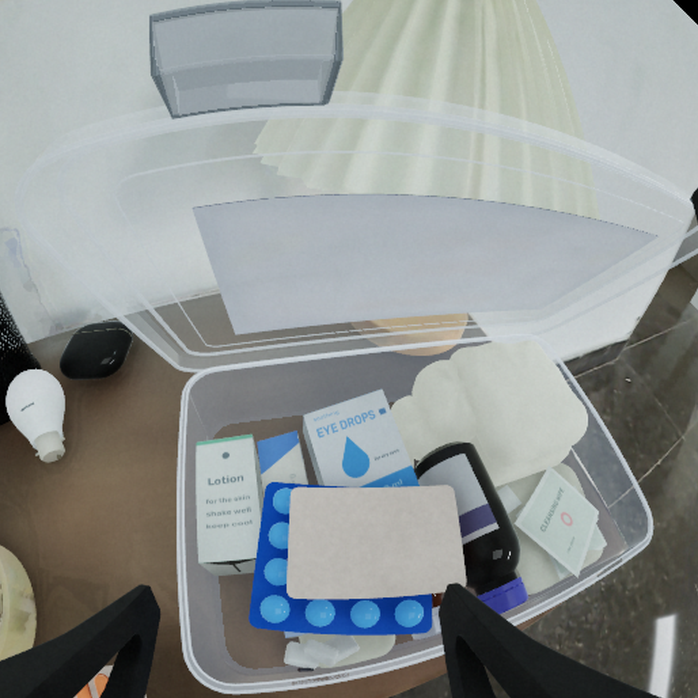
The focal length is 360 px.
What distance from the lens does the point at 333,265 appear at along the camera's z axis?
11.2cm

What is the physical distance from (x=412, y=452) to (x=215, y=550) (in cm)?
11.5

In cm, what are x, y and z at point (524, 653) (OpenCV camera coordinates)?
(3.6, 5.6, 4.5)

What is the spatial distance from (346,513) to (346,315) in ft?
0.28

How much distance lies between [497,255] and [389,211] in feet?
0.18

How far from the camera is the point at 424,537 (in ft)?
0.43

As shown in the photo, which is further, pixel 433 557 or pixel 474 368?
pixel 474 368

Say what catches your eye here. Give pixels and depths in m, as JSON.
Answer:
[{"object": "pill strip", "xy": [420, 558], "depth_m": 0.125}, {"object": "white light bulb", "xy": [31, 409], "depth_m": 0.160}]

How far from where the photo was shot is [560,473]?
191mm

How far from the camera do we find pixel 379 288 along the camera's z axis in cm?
13.6

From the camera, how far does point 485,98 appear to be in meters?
0.11

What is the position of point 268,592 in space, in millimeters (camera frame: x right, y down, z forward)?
(-30, 96, 117)

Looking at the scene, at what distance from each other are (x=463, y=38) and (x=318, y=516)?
20.7 cm

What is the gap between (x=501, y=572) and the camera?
0.416 feet

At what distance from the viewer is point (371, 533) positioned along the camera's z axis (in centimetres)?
13.2

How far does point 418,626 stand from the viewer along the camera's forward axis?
0.367 feet
